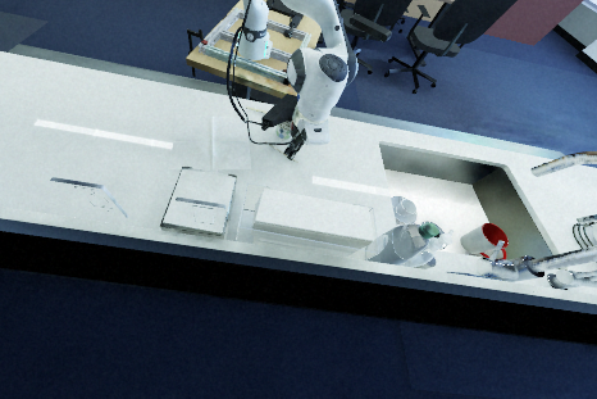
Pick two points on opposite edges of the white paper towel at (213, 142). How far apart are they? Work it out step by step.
Actual span: about 24.8 cm
Edge pixels: (172, 141), (249, 144)
Apparent span = sqrt((249 - 172)^2 + (144 - 141)^2) = 77 px
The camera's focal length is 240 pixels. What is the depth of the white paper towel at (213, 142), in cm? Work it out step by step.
Depth = focal length * actual span / apparent span = 240 * 24.8 / 77 = 77.3 cm
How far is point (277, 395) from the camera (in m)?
1.116
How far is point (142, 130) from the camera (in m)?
0.775
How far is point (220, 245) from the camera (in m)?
0.515
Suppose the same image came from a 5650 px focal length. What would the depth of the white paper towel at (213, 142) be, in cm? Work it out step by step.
Depth = focal length * actual span / apparent span = 5650 * 24.8 / 77 = 1819.7 cm
